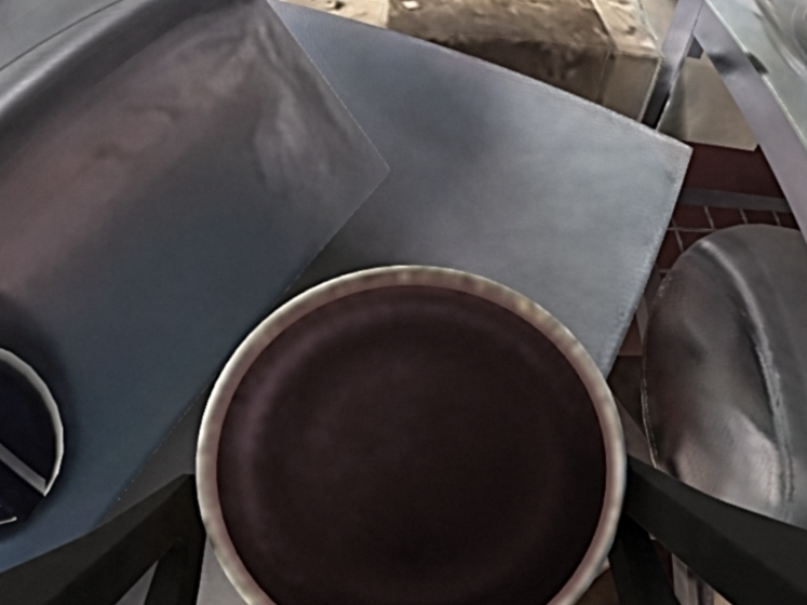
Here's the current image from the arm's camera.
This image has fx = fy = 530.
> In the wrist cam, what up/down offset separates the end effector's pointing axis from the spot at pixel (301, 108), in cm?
up 7.3
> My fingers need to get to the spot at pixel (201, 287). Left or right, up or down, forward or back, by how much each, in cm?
left 5.2 / up 2.9 / forward 4.4
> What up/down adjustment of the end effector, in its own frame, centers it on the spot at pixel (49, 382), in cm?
up 1.8
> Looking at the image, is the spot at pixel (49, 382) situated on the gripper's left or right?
left
